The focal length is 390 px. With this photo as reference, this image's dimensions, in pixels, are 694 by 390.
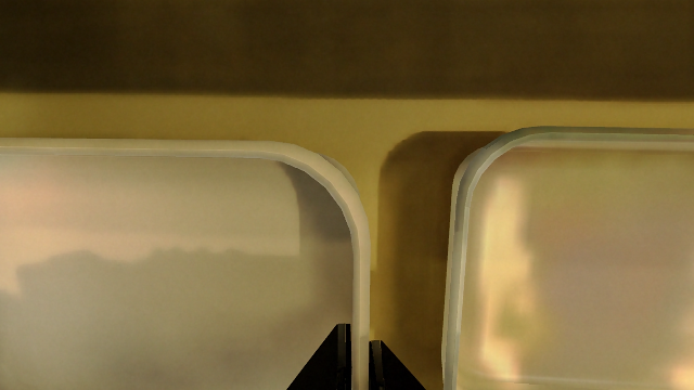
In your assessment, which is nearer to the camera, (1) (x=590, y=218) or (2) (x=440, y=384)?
(1) (x=590, y=218)

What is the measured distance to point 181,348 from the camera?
0.656ft

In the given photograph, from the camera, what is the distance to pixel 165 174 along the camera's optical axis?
0.593ft

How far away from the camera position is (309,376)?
0.340 ft

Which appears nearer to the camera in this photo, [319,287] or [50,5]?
[319,287]

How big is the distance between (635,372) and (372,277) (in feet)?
0.50

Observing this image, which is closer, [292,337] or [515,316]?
[292,337]

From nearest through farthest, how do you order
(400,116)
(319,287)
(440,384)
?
(319,287) < (400,116) < (440,384)

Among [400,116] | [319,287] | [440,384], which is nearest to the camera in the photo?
[319,287]

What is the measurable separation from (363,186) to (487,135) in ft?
0.23

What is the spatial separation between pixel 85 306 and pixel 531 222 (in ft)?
0.78

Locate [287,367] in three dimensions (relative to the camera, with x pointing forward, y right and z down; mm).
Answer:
(193, -29, 86)

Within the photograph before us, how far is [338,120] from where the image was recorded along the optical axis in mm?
207

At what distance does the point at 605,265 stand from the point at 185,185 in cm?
21.6

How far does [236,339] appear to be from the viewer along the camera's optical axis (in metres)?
0.19

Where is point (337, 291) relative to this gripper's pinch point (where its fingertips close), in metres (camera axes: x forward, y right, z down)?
(0.047, -0.008, -0.014)

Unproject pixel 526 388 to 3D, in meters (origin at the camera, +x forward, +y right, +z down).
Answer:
(0.217, 0.100, 0.108)

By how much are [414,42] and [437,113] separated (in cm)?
3.7

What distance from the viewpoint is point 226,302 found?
0.19 meters

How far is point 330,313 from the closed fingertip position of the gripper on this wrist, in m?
0.05

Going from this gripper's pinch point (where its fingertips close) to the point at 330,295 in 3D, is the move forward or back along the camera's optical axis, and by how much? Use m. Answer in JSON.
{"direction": "forward", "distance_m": 0.048}

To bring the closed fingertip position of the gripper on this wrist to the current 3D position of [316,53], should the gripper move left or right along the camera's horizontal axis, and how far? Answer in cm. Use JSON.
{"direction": "left", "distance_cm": 1.9}

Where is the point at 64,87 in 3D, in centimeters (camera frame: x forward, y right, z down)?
(21.8, -15.8, -6.0)

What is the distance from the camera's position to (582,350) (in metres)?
0.21

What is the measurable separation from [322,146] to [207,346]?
11.8 centimetres

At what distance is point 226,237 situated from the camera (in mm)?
183

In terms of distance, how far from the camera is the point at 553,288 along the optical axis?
210mm
